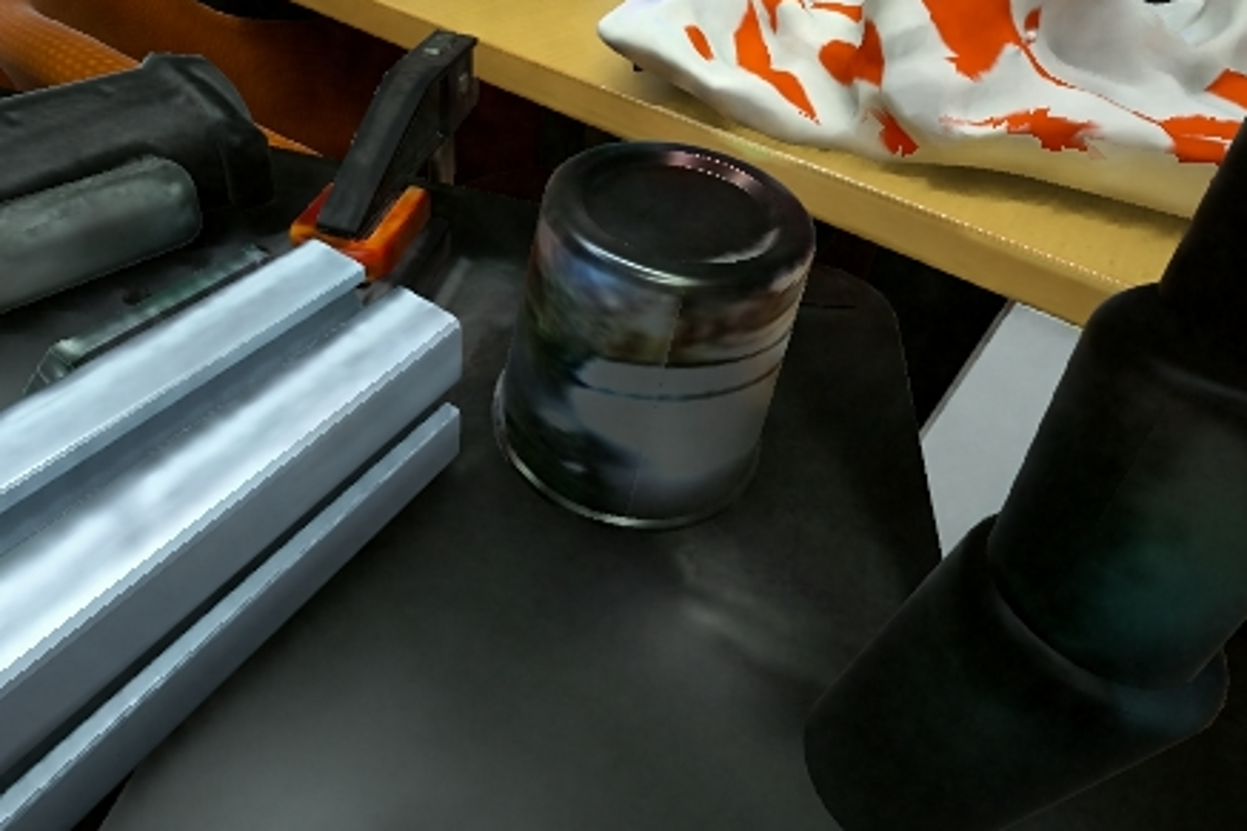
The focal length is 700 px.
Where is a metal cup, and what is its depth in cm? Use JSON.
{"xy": [614, 326], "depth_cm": 12.6}
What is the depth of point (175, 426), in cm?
11.4
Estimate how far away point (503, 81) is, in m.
0.476
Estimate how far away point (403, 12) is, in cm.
50.5
